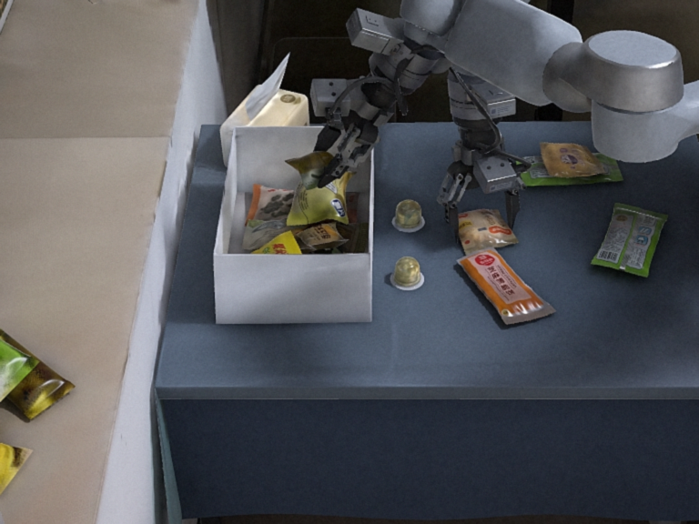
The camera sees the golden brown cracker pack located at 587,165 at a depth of 202 centimeters.
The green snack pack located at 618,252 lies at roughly 188 centimeters from the camera.
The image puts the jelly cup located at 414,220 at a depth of 194 centimeters.
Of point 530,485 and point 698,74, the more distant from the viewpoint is point 698,74.
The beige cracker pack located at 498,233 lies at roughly 192 centimeters from the camera.
